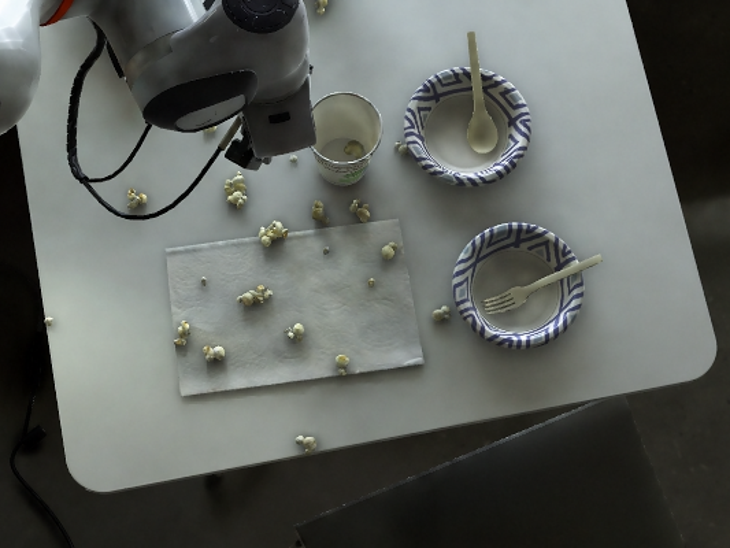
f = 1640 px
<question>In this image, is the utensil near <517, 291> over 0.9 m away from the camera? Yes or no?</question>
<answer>Yes</answer>
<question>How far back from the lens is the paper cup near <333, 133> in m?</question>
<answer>2.0 m</answer>
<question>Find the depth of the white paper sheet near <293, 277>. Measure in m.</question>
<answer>1.9 m</answer>
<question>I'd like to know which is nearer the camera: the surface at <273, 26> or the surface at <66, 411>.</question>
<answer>The surface at <273, 26></answer>
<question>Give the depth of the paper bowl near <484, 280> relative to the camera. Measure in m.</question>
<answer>1.9 m</answer>
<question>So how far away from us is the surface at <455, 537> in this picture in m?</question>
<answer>2.1 m</answer>
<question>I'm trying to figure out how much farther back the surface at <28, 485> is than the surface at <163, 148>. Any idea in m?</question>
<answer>0.6 m</answer>
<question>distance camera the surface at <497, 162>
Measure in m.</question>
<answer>2.0 m</answer>
